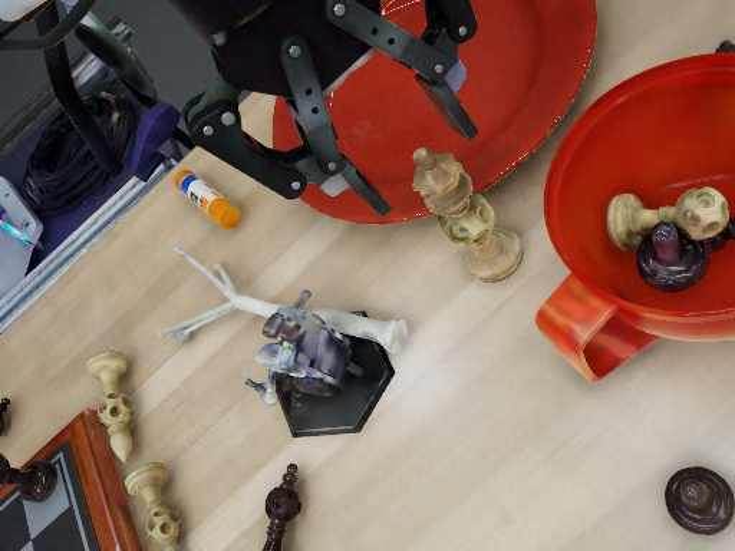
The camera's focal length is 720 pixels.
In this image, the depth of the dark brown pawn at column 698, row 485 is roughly 319 mm.
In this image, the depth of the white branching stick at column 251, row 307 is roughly 512 mm.
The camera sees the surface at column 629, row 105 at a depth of 383 mm.
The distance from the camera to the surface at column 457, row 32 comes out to 324 mm.
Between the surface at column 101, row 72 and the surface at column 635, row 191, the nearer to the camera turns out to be the surface at column 635, row 191.
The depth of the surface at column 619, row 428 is 381 mm.
